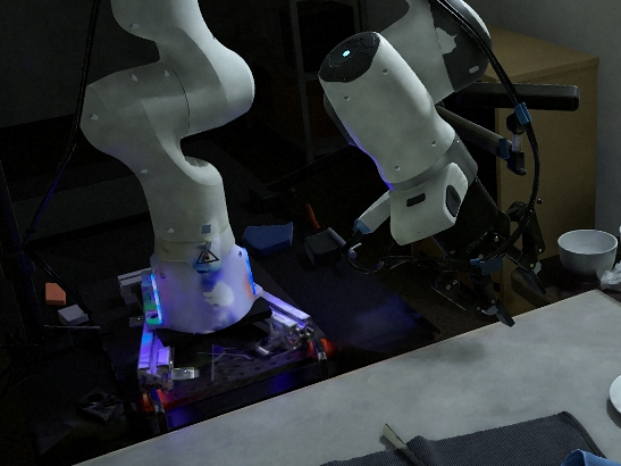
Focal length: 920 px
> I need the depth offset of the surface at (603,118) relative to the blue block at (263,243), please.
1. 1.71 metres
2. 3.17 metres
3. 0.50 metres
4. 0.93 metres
4.
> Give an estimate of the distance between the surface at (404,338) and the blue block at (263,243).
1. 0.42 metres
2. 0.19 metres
1.
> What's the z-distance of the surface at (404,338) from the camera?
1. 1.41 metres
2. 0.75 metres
1.
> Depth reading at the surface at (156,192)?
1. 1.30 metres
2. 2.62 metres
1.
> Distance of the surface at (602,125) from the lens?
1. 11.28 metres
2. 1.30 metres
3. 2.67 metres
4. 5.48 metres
3.
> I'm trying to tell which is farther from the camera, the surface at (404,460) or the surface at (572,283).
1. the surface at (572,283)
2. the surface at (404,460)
1.
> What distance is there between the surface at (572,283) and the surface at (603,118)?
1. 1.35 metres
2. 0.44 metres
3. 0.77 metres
3.
